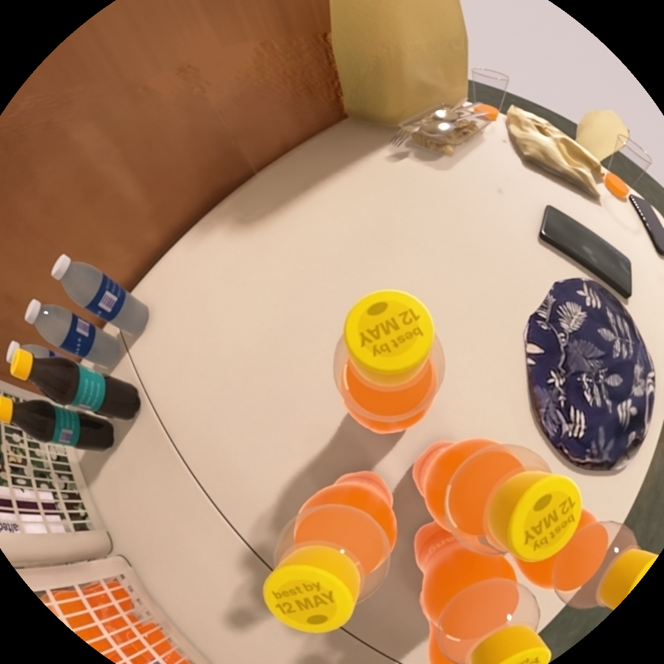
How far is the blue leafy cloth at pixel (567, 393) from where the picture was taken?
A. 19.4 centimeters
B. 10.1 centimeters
A

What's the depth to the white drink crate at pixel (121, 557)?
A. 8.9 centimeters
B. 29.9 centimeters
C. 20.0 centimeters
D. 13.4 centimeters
C

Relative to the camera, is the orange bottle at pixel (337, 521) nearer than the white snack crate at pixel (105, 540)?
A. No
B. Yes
B

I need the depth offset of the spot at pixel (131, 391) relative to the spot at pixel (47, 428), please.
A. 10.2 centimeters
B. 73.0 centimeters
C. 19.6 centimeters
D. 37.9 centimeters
A

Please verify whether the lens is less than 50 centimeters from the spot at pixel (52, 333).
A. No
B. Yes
B

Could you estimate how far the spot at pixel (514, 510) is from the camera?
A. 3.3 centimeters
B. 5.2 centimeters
B

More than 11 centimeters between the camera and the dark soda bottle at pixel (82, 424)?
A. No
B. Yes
B

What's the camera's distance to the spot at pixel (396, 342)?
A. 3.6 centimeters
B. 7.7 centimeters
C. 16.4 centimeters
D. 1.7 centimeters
B

